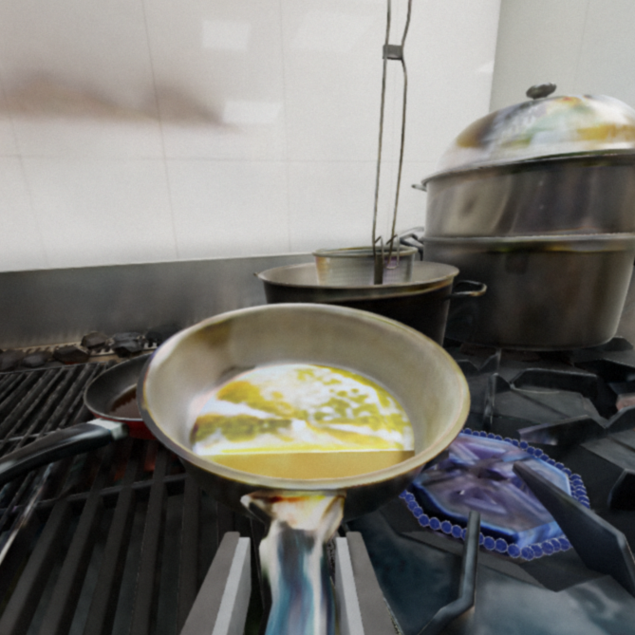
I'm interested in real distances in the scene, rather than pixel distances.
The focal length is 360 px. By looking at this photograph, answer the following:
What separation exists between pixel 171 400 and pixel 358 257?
0.927ft

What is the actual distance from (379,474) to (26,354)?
696 millimetres

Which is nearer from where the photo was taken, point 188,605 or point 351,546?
point 351,546

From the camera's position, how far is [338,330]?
311 millimetres

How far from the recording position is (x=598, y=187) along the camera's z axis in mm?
492

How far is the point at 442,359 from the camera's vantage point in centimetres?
24.1

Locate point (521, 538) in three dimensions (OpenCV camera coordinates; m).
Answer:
(0.150, 0.167, 0.256)

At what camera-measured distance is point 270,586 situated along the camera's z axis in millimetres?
87

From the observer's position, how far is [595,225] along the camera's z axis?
1.648 ft

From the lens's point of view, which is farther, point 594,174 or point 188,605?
point 594,174

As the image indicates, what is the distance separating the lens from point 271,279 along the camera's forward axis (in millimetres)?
592

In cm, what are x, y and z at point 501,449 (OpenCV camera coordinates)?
(18.6, 14.0, 36.2)

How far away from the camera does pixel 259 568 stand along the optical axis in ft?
0.70

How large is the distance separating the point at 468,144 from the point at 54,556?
67.0 centimetres

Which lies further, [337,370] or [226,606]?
[337,370]

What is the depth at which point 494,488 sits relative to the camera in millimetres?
305

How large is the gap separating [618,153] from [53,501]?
2.296ft
